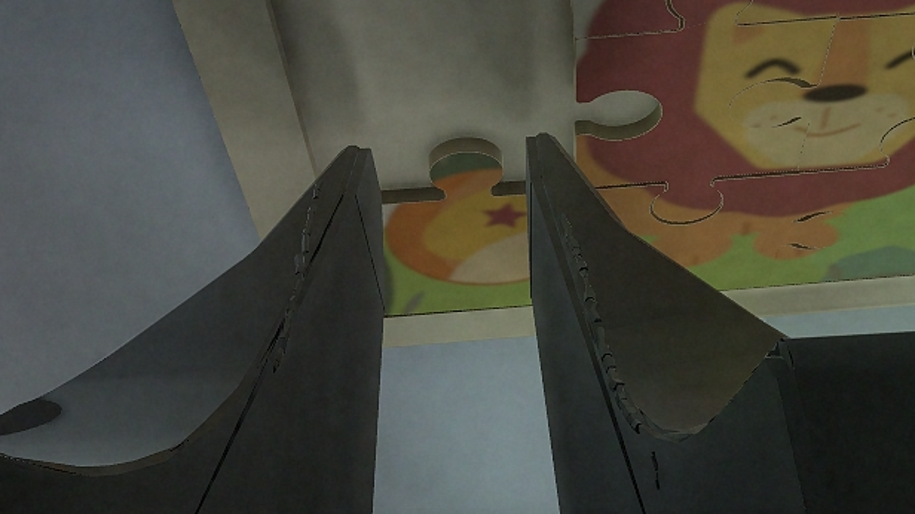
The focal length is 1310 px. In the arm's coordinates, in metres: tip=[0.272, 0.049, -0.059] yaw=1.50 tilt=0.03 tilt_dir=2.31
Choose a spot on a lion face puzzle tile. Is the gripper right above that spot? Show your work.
Lion face puzzle tile: pixel (868, 100)
Where the gripper would land: (440, 61)
Offset right in the image: about 0.051 m
Offset up in the image: about -0.010 m
Image right, in the arm's axes = (cos(yaw), sin(yaw)) = (cos(1.50), sin(1.50)) = (0.071, 0.997)
Image up, in the arm's axes = (-sin(yaw), cos(yaw)) = (-0.997, 0.071)
Move = offset right * image right + offset up * image up = 0.051 * (0.071, 0.997) + (-0.010) * (-0.997, 0.071) = (0.014, 0.050) m
Target = tip + move = (0.272, 0.049) + (0.014, 0.050) = (0.286, 0.099) m
Distance to move = sqrt(0.014^2 + 0.050^2) = 0.052 m
Lined up (within 0.02 m)? 0.052 >= 0.02, so no
